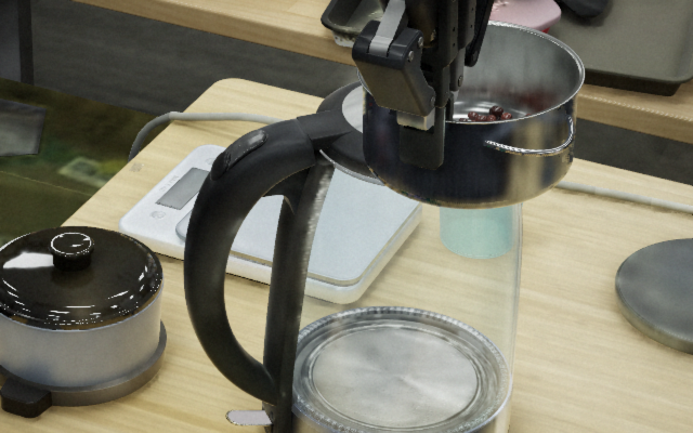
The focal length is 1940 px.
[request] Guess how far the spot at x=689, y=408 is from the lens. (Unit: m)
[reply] ~1.34 m
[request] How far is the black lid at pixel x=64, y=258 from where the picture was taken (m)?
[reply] ~1.30 m
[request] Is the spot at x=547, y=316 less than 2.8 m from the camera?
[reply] Yep
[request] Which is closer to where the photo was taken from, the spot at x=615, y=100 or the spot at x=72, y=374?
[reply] The spot at x=72, y=374
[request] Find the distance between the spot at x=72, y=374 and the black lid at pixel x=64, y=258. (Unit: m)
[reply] ~0.08 m
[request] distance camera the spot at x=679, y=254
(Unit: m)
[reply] ~1.48 m
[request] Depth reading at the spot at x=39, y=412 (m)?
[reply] ~1.29 m
